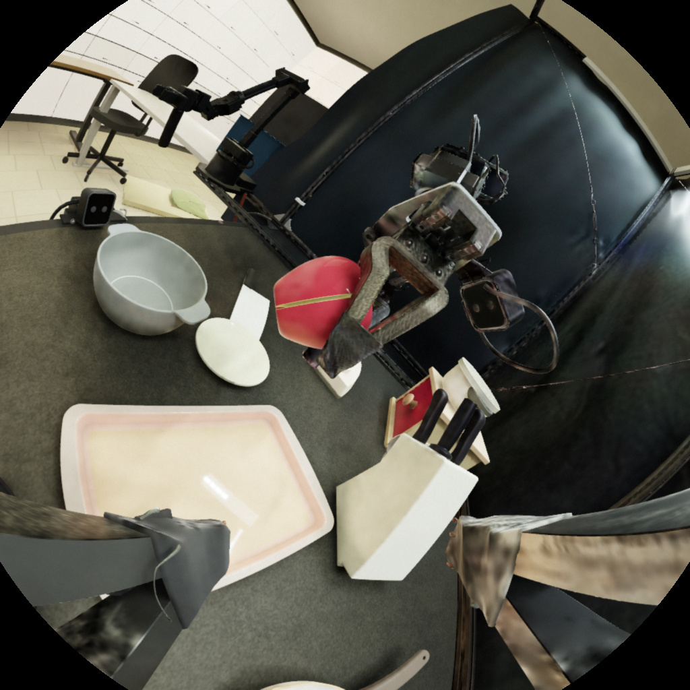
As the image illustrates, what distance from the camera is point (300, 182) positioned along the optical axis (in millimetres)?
750

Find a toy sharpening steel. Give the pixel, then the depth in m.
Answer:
[467,408], 0.227 m

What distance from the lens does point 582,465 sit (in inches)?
11.89

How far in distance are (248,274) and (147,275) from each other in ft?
0.641

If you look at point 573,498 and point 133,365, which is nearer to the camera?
point 133,365

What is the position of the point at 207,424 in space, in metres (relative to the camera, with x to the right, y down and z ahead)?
(-0.125, 0.072, 0.226)

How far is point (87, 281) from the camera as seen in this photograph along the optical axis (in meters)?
0.202

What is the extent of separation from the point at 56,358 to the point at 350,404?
39.1 cm

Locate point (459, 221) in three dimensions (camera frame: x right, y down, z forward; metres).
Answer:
(0.060, -0.065, 0.130)

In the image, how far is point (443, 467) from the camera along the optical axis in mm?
206

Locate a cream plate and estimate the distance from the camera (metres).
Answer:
(238, 366), 0.306 metres

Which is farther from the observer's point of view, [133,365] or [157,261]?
[157,261]

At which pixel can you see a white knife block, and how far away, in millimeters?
(377, 501), 231 millimeters

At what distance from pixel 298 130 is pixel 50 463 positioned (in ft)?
5.753

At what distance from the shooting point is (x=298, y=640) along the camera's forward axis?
0.130 m

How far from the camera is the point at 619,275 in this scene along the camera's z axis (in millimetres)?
488

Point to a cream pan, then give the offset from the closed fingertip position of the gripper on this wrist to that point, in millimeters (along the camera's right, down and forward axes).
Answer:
(421,653), offset (72, 238, 80)

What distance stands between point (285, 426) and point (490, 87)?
101.5cm

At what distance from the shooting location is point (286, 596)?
15.8 centimetres

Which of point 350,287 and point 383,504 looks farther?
point 383,504

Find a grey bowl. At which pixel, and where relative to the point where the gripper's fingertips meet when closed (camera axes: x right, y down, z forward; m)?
[170,279], offset (-0.207, -0.126, 0.226)

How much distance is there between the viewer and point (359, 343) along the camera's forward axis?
0.493 ft
